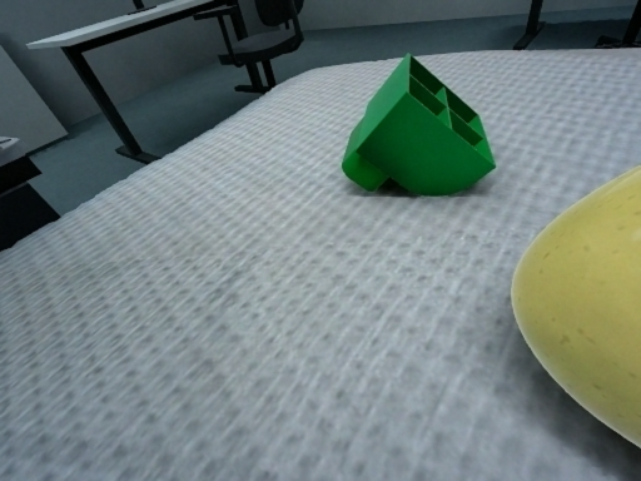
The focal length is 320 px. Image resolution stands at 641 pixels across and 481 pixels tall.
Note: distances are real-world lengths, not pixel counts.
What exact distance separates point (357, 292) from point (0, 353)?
0.557 ft

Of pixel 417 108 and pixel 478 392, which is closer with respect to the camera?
pixel 478 392

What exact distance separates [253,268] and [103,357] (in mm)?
73

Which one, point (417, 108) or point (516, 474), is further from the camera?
point (417, 108)

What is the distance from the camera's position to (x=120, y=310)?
155mm

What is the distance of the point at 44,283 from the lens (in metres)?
0.181

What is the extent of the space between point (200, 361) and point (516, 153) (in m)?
0.200

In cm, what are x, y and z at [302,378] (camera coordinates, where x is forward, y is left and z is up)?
(11.3, 0.6, -4.9)

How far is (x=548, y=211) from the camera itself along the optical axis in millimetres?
148

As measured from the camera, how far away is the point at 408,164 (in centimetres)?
16.0

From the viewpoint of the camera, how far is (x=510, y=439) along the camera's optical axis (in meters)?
0.089

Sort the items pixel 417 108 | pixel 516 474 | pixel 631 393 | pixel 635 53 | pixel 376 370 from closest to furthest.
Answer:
pixel 631 393 < pixel 516 474 < pixel 376 370 < pixel 417 108 < pixel 635 53

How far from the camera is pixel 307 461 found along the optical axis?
9.4 centimetres

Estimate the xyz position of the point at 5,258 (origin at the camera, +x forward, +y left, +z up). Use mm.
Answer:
(208, 207, -12)

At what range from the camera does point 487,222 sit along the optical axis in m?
0.150

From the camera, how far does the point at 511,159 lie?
18.2 centimetres

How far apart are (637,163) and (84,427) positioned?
10.72 inches
